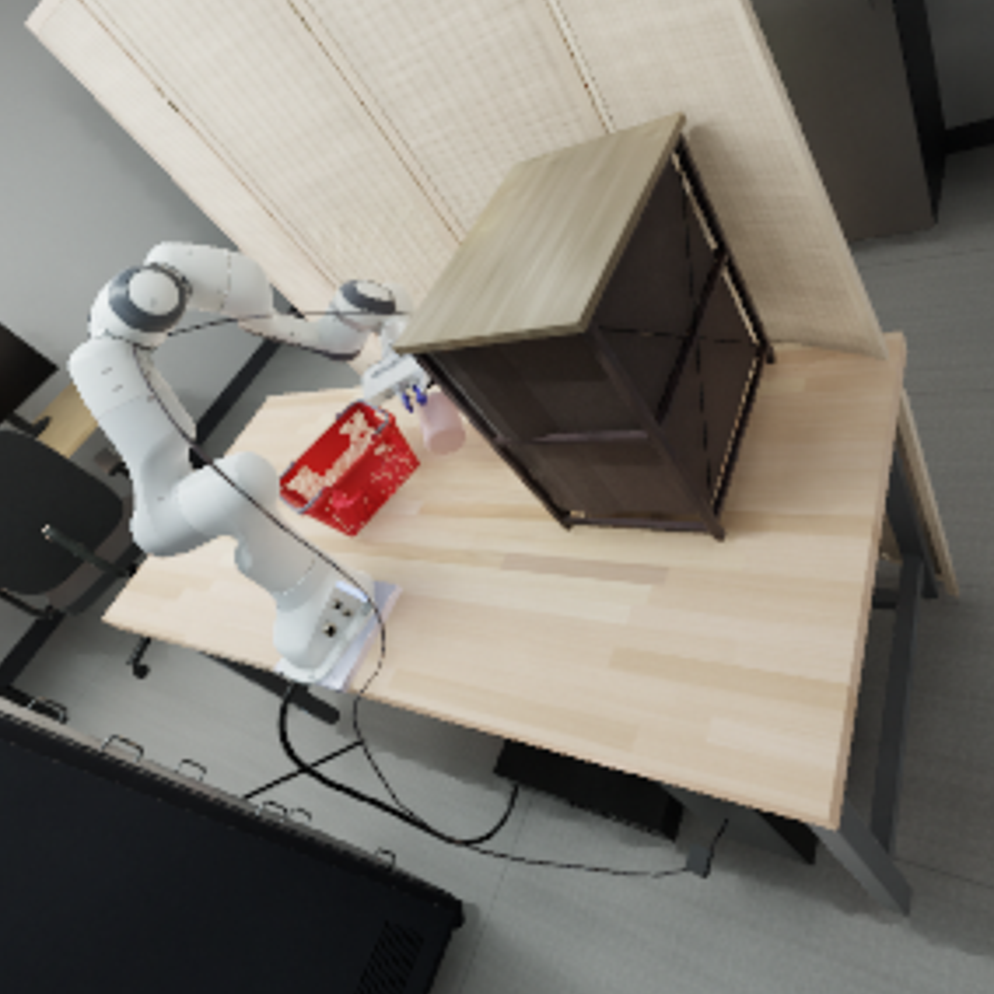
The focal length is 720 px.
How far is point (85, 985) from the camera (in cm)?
104.9
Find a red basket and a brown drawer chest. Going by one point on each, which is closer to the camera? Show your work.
Red basket: at (320, 460), depth ≈ 161.2 cm
Brown drawer chest: at (617, 418), depth ≈ 95.6 cm
Depths: 95.6 < 161.2
Answer: brown drawer chest
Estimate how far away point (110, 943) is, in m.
1.076
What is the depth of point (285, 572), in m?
1.225
